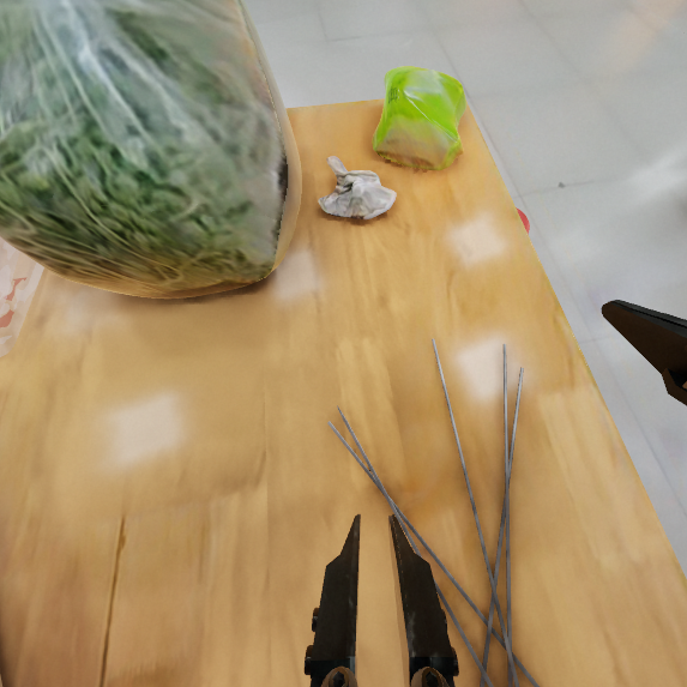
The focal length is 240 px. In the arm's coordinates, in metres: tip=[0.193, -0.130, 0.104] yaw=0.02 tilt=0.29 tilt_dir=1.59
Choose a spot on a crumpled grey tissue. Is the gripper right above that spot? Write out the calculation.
Crumpled grey tissue: at (366, 191)
Going straight down, the gripper lands at: (371, 479)
Gap right in the image ≈ -0.005 m
Gap up in the image ≈ 0.254 m
Image right, in the arm's axes = (cos(yaw), sin(yaw)) = (cos(0.02), sin(0.02)) = (1.000, 0.020)
Image up, in the arm's axes = (-sin(yaw), cos(yaw)) = (-0.020, 1.000)
Move = gap right × image right + gap up × image up = -0.005 × (1.000, 0.020) + 0.254 × (-0.020, 1.000) = (-0.010, 0.254) m
New position = tip + move = (0.193, -0.130) + (-0.010, 0.254) = (0.183, 0.124) m
Length of the move = √((-0.010)² + 0.254²) = 0.254 m
Lined up (within 0.02 m)? 0.254 ≥ 0.02, so no
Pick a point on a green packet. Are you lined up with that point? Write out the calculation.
Green packet: at (441, 104)
Going straight down, the gripper lands at: (371, 479)
Gap right in the image ≈ 0.077 m
Gap up in the image ≈ 0.360 m
Image right, in the arm's axes = (cos(yaw), sin(yaw)) = (cos(0.02), sin(0.02)) = (1.000, 0.020)
Image up, in the arm's axes = (-sin(yaw), cos(yaw)) = (-0.020, 1.000)
Move = gap right × image right + gap up × image up = 0.077 × (1.000, 0.020) + 0.360 × (-0.020, 1.000) = (0.070, 0.362) m
New position = tip + move = (0.193, -0.130) + (0.070, 0.362) = (0.263, 0.232) m
Length of the move = √(0.070² + 0.362²) = 0.369 m
Lined up (within 0.02 m)? 0.369 ≥ 0.02, so no
